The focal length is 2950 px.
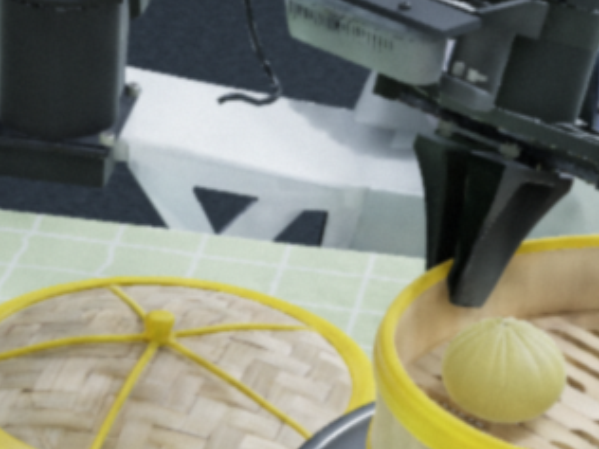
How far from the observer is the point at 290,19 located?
1266 mm

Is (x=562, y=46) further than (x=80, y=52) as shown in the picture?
No

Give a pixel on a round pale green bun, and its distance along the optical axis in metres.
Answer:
(505, 360), 1.223 metres

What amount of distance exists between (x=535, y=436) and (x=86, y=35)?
20.20 inches

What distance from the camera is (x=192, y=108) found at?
1.806 meters

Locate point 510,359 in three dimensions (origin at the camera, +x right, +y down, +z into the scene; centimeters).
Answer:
(8.8, 5.6, 122.3)

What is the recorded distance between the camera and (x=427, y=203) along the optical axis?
129.5cm

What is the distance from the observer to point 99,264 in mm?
1625

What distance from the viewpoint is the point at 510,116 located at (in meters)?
1.256

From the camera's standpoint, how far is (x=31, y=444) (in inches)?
55.75

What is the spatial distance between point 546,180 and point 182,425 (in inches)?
9.81

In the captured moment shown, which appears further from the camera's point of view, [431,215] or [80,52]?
[80,52]

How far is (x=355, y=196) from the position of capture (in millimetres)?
1862

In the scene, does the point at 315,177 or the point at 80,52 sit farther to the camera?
the point at 315,177

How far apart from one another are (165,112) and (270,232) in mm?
107

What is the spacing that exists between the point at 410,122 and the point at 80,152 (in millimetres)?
337

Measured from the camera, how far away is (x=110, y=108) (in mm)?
1695

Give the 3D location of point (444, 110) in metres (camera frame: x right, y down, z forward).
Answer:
(0.063, -0.050, 1.288)
